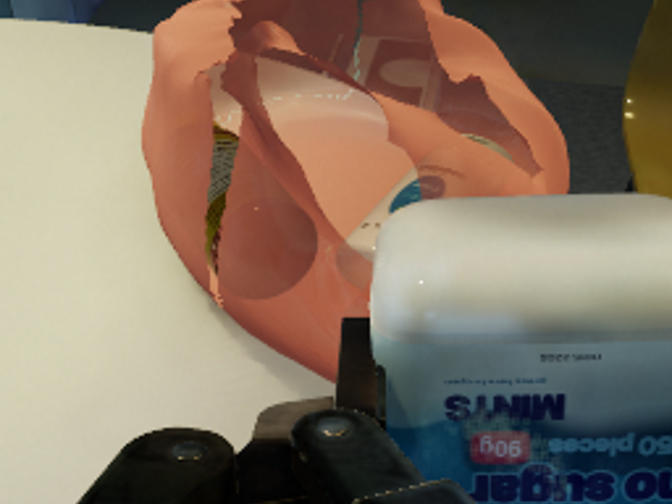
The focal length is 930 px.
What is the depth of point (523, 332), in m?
0.136
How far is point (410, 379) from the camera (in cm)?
14.1
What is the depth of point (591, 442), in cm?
14.4
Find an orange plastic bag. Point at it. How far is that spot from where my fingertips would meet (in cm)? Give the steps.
Where the fingertips would meet: pixel (531, 361), depth ≈ 17.1 cm
Orange plastic bag: pixel (297, 185), depth ≈ 29.8 cm
Ahead = object depth − fingertip depth = 29.8 − 17.1 = 12.7 cm
Right of the fingertips ≈ -5.6 cm
Down from the fingertips ≈ -4.9 cm
Total distance = √(ahead² + right² + down²) = √(12.7² + (-5.6)² + (-4.9)²) = 14.7 cm
